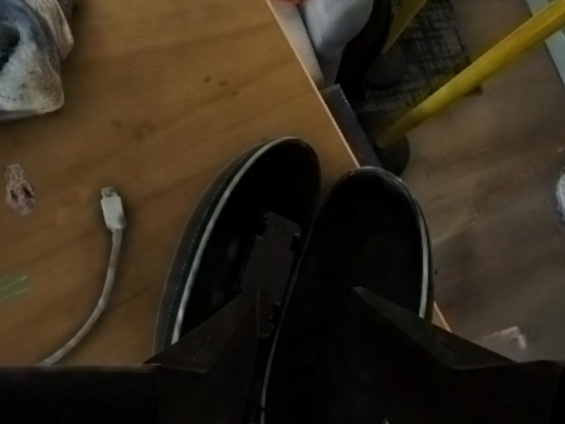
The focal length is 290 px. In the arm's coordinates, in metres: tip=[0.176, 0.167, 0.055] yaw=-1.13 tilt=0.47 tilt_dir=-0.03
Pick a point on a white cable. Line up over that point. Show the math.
White cable: pixel (115, 204)
Going straight down, the gripper lands at: (276, 291)
Gap right in the image: about -0.087 m
Gap up in the image: about 0.048 m
Image right, in the arm's axes = (cos(yaw), sin(yaw)) = (cos(-1.13), sin(-1.13)) = (0.427, -0.904)
Image up, in the arm's axes = (-sin(yaw), cos(yaw)) = (0.904, 0.427)
Move = gap right * image right + gap up * image up = -0.087 * (0.427, -0.904) + 0.048 * (0.904, 0.427) = (0.006, 0.099) m
Target = tip + move = (0.176, 0.167) + (0.006, 0.099) = (0.182, 0.266) m
Length of the move = sqrt(0.006^2 + 0.099^2) = 0.099 m
Lined up already (within 0.02 m)? 0.099 >= 0.02, so no
